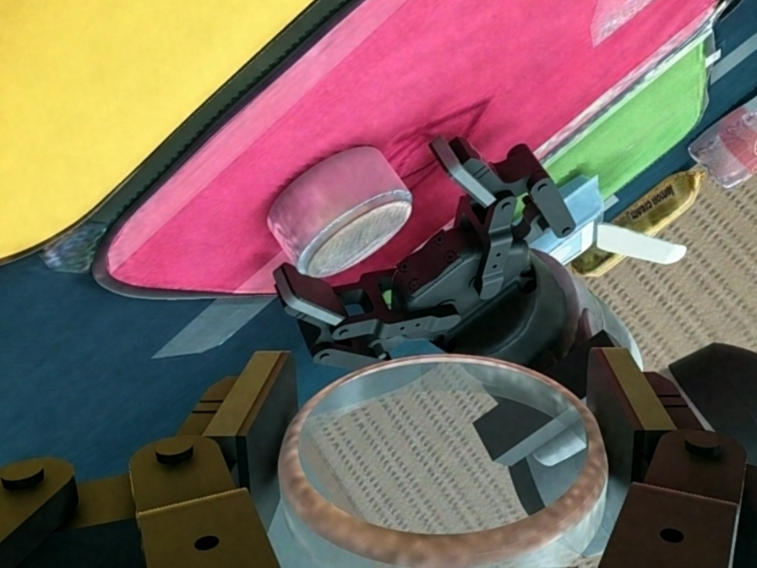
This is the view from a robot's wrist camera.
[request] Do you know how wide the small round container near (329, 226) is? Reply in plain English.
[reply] The physical width of the small round container near (329, 226) comes out to 0.056 m.
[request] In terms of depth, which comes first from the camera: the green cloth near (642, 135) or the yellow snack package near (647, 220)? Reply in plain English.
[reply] Out of the green cloth near (642, 135) and the yellow snack package near (647, 220), closest to the camera is the green cloth.
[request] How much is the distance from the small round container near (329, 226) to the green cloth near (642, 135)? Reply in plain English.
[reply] The small round container near (329, 226) and the green cloth near (642, 135) are 0.408 m apart.
